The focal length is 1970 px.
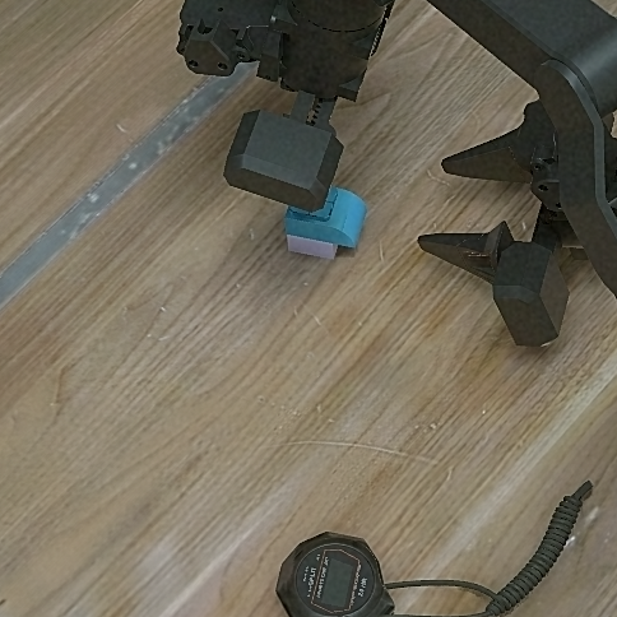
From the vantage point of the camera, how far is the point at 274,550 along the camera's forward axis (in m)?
1.203

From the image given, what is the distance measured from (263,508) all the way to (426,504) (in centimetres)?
10.1

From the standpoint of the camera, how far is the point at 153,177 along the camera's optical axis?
1.364m

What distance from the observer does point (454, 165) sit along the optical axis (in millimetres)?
1301

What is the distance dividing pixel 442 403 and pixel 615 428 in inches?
4.28

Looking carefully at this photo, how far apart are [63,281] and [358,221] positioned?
0.203 m

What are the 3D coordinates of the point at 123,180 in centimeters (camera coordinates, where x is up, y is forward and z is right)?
(8.9, 136.4, -12.9)

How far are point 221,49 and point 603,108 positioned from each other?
0.283 metres

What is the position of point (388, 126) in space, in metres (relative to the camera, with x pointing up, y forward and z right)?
(0.127, 1.381, 0.056)

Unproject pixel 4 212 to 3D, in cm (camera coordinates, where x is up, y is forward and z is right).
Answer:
(6.6, 135.3, -21.0)

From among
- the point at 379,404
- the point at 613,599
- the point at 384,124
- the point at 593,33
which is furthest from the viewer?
the point at 384,124

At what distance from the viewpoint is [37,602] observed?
118.9 cm

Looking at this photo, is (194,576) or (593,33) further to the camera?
(194,576)

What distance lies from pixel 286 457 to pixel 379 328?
113 mm

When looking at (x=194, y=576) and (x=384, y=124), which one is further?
(x=384, y=124)

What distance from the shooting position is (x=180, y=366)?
50.32 inches

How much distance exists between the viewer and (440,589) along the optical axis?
1184 millimetres

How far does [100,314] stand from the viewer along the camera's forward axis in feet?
4.275

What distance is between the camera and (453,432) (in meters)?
1.243

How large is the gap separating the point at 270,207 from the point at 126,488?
23.4 centimetres

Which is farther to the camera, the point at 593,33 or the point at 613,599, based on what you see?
the point at 613,599

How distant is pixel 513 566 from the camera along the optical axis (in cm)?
119.1

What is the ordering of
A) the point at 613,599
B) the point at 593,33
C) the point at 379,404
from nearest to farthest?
the point at 593,33 < the point at 613,599 < the point at 379,404
